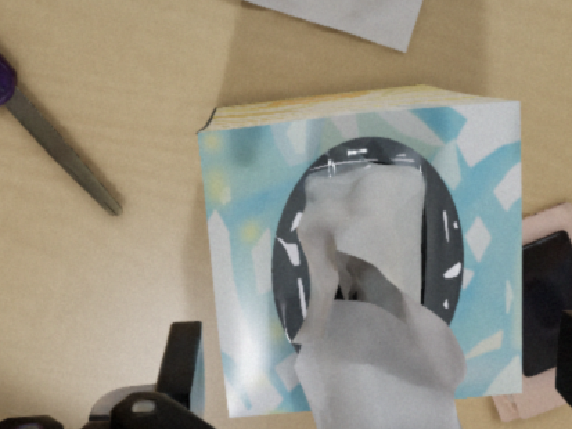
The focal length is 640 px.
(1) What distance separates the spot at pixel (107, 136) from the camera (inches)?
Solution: 13.6
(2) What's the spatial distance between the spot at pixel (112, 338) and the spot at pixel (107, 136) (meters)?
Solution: 0.119
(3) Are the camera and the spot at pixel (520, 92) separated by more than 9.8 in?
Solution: yes
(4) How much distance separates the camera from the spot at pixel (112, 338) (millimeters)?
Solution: 373
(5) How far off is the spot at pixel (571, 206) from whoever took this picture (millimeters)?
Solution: 363
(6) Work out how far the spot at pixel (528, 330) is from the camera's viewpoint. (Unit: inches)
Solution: 14.5
